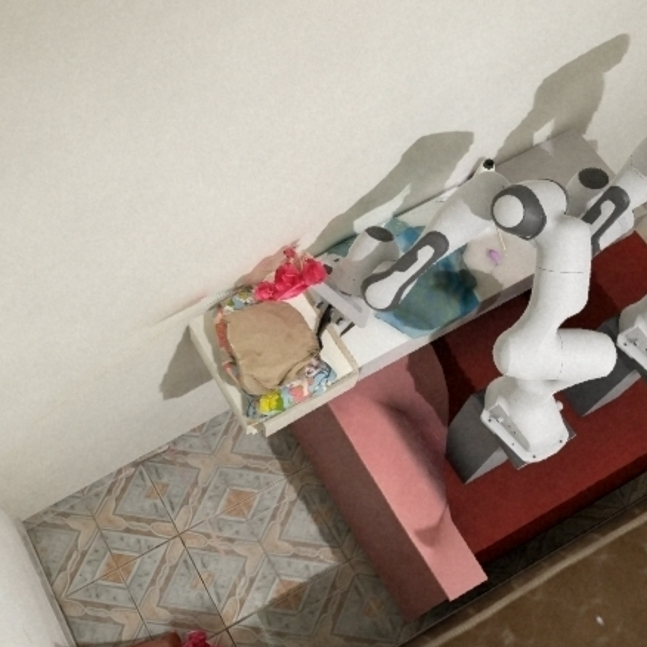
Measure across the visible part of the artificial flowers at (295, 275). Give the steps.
Actual size ~ 14.3 cm
Opposite edges: (275, 301), (311, 255)
Size in pixels = sqrt((311 - 275)**2 + (301 - 255)**2) = 58 px
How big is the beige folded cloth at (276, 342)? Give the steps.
Actual size ~ 20.7 cm
Opposite edges: (234, 358), (311, 330)
Size in pixels = sqrt((311 - 234)**2 + (358 - 330)**2) = 82 px
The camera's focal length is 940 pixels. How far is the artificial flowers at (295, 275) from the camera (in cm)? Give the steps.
Distance = focal length * actual size / size in pixels = 940 * 14.3 / 58 = 231.8 cm
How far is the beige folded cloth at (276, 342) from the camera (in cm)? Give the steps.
Distance = focal length * actual size / size in pixels = 940 * 20.7 / 82 = 237.3 cm
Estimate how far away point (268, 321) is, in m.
2.389
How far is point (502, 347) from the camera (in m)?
2.020
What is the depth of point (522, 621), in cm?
231.6
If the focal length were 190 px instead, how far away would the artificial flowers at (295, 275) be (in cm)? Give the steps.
Distance = focal length * actual size / size in pixels = 190 * 14.3 / 58 = 46.8 cm
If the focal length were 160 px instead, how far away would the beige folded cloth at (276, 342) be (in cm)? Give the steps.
Distance = focal length * actual size / size in pixels = 160 * 20.7 / 82 = 40.4 cm
